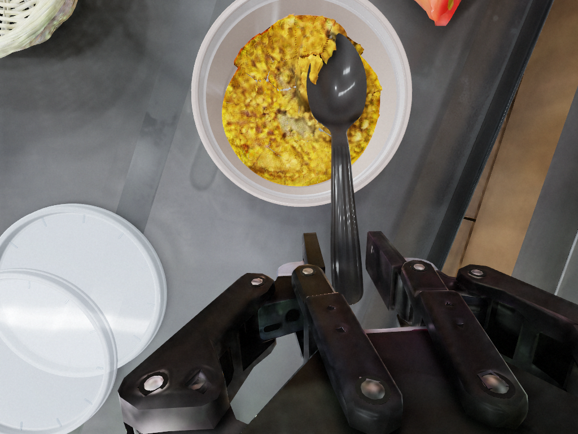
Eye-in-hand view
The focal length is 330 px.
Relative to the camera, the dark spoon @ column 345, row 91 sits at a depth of 20.3 centimeters.
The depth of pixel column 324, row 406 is 7.1 centimeters.
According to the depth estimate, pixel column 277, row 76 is 21.0 centimeters from the camera.
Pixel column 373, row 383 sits 6.7 centimeters from the camera.
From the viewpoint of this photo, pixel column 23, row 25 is 15.2 centimeters away.
